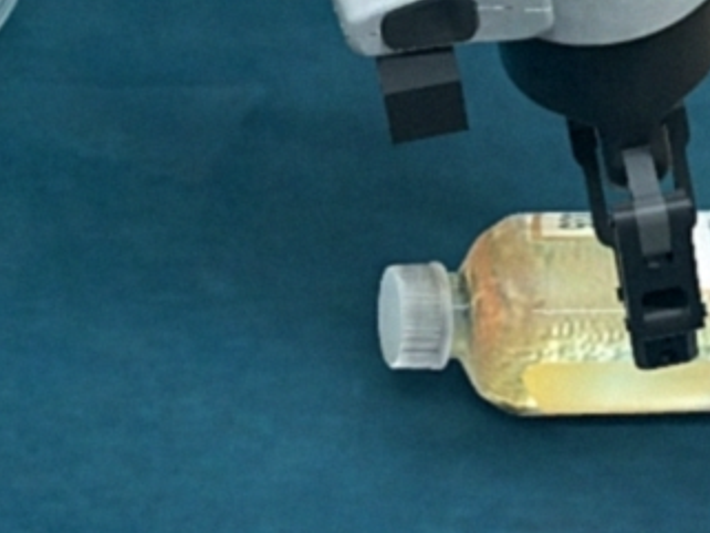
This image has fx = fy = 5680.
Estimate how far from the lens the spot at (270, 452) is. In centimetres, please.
194 cm.
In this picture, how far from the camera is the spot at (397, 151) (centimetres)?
Estimated at 205 cm.
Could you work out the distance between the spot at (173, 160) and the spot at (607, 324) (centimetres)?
Somewhere around 18 cm.
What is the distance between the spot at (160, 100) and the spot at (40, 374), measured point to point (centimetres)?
14 cm or so.
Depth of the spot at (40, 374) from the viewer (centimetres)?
It's 195 cm away.
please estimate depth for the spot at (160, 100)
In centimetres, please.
Depth: 204 cm.
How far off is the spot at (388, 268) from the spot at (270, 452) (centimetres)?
It's about 8 cm.
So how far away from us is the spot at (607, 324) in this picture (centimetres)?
Roughly 193 cm from the viewpoint.
